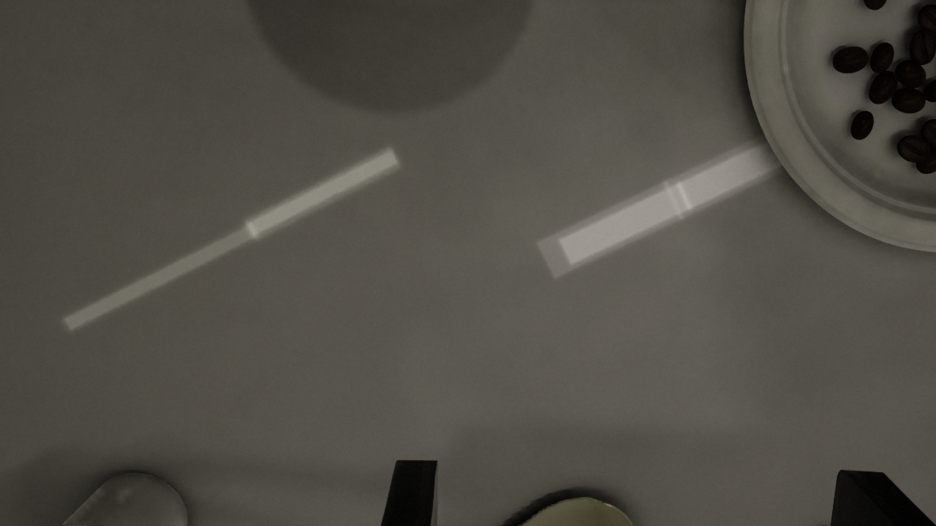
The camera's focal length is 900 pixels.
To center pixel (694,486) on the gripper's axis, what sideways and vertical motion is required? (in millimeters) 53 right, 76 down
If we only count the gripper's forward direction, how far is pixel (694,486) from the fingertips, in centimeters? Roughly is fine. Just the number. 17
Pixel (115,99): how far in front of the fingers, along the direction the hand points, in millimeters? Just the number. 156
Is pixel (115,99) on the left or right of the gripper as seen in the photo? left
